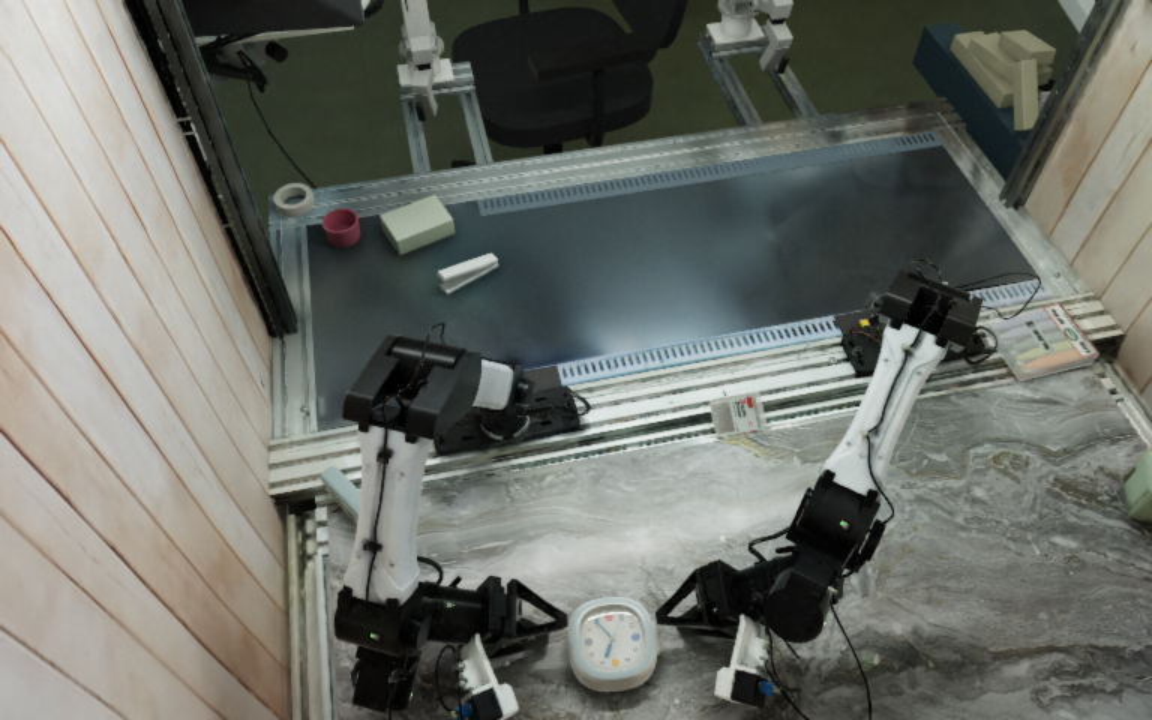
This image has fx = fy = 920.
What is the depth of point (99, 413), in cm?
73.3
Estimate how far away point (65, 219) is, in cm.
73.3
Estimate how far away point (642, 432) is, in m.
1.283
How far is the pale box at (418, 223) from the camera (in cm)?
146.4
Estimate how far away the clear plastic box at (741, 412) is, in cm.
127.4
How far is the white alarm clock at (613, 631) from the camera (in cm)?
102.8
